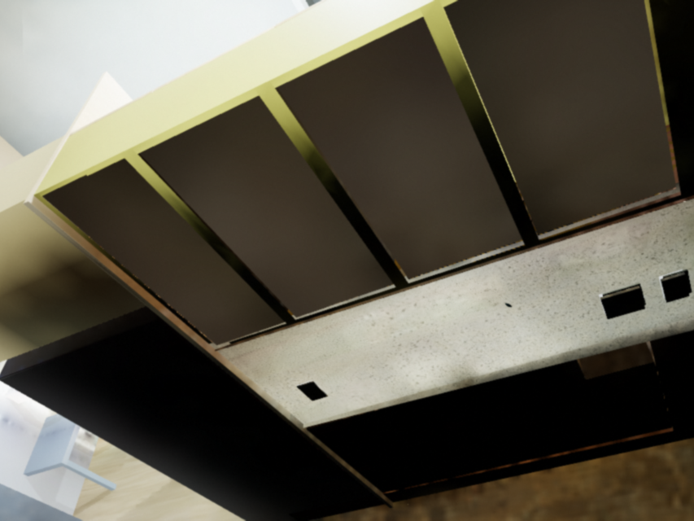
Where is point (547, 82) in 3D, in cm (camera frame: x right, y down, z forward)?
(45.7, -40.4, 133.1)

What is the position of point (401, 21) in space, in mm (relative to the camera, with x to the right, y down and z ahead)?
(113, -492, 1221)

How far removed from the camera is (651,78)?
1317mm

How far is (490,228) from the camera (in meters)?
1.654

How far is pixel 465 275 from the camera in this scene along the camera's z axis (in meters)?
1.791

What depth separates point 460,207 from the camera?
5.250ft

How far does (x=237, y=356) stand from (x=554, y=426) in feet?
4.377

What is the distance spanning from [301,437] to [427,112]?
1593mm

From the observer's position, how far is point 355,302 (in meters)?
1.875

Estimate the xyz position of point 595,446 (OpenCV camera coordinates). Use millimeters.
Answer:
(1086, 811, 2544)

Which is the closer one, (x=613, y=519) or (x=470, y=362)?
(x=470, y=362)

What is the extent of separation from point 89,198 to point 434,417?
4.969 ft

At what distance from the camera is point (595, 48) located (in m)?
1.270

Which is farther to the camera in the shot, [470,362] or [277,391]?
[277,391]

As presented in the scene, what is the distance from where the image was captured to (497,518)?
266.7 cm

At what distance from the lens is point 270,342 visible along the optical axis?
2.048 m

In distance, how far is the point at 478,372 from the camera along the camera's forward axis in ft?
7.094

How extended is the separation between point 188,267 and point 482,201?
0.879 meters

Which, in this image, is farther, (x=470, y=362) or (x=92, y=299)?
(x=470, y=362)

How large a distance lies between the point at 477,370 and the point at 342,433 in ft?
2.200

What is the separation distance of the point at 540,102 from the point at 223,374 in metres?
1.425

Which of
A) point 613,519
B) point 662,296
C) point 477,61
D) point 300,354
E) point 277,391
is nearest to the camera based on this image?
point 477,61

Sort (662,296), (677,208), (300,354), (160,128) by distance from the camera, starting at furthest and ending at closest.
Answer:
(300,354) → (662,296) → (677,208) → (160,128)
